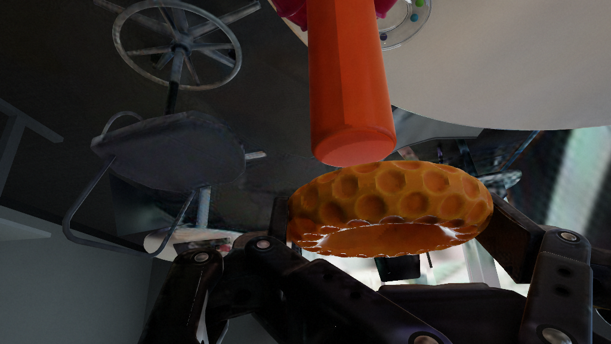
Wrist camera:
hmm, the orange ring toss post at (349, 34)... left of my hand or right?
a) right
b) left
b

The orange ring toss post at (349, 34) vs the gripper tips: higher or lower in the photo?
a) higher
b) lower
a

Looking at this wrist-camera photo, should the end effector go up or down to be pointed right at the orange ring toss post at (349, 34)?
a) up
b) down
a

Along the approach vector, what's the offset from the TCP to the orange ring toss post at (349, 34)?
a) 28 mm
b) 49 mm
a

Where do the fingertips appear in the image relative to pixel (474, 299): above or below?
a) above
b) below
a

